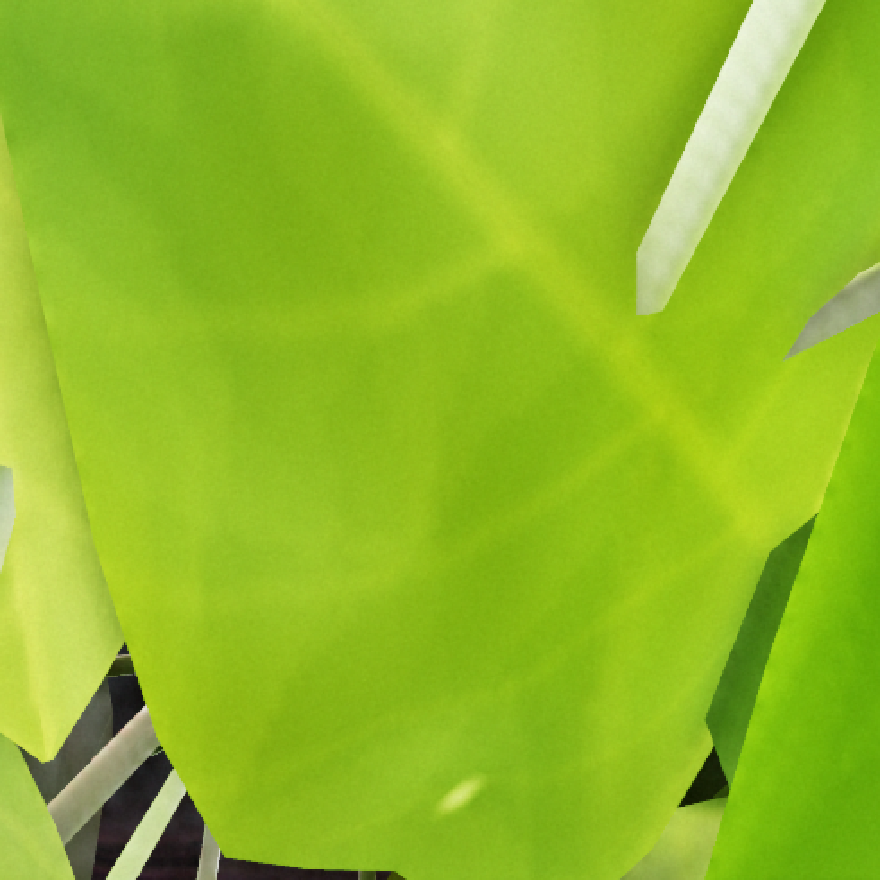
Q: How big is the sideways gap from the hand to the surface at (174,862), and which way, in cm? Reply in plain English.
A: Roughly 3.7 cm to the left.
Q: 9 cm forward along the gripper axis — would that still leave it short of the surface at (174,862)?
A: no
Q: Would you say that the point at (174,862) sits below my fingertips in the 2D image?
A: Yes.
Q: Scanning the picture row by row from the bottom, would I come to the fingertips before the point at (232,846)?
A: No.
